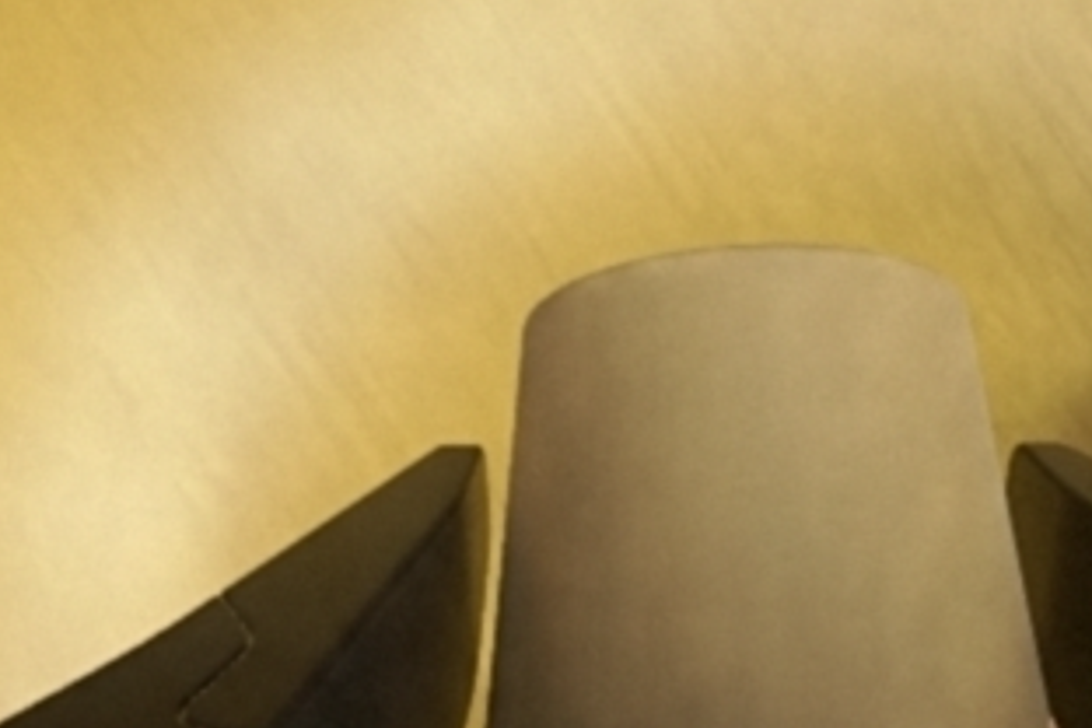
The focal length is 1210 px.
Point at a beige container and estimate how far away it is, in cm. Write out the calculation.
Location: (831, 470)
Opposite edges: (497, 614), (1028, 614)
Size in pixels = 1028 - 497 = 531 px
True size ≈ 3.7 cm
Depth = focal length × true size / size in pixels = 1210 × 3.7 / 531 = 8.4 cm
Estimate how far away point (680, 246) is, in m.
0.199
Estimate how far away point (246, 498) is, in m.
0.187
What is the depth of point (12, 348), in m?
0.183
